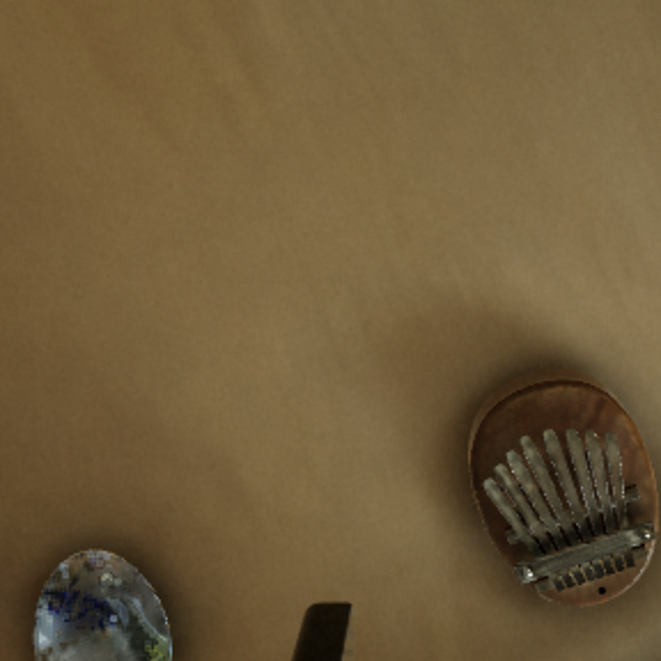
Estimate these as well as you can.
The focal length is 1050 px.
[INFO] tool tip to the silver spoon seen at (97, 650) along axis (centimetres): 14.4
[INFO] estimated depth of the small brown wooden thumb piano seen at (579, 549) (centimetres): 30.0
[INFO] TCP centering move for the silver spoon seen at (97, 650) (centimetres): left by 13.7, down by 7.8
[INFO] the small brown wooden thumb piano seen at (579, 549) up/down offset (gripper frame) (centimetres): down by 3.9
